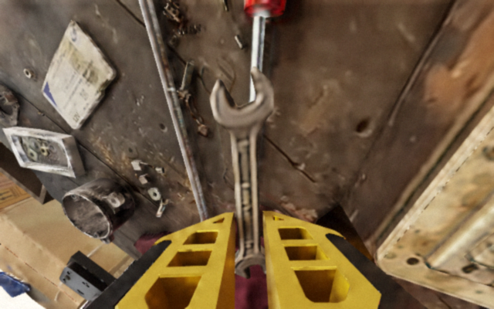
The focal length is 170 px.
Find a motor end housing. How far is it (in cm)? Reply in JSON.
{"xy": [89, 204], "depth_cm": 19.5}
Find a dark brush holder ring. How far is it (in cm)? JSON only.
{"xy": [16, 106], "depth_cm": 18.0}
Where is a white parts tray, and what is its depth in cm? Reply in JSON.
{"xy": [72, 154], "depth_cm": 18.2}
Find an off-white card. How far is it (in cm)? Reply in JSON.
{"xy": [91, 73], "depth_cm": 14.4}
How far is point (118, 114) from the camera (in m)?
0.158
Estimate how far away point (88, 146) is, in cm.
18.2
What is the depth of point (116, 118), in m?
0.160
